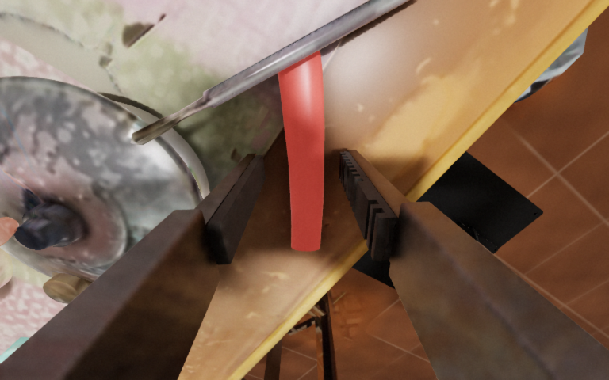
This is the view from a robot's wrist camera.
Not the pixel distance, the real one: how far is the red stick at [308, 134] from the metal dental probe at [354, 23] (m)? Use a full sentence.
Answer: Taking depth into account, the red stick at [308, 134] and the metal dental probe at [354, 23] are 0.039 m apart.
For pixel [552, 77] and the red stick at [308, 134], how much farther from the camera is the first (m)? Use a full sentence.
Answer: The distance from the camera to pixel [552, 77] exceeds that to the red stick at [308, 134] by 0.433 m.
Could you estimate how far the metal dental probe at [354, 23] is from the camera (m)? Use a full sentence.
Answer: Along the camera's viewing axis, the metal dental probe at [354, 23] is 0.069 m out.
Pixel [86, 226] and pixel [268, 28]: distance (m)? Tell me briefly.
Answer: The distance of pixel [86, 226] from pixel [268, 28] is about 0.098 m.
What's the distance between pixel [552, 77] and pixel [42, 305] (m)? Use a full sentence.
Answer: Measured point to point, pixel [552, 77] and pixel [42, 305] are 0.935 m apart.
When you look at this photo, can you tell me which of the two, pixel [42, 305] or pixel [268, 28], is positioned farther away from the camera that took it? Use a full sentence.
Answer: Measured from the camera, the farther of pixel [42, 305] and pixel [268, 28] is pixel [42, 305].
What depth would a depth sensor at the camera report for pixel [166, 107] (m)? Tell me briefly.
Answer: From the lens, pixel [166, 107] is about 0.094 m away.
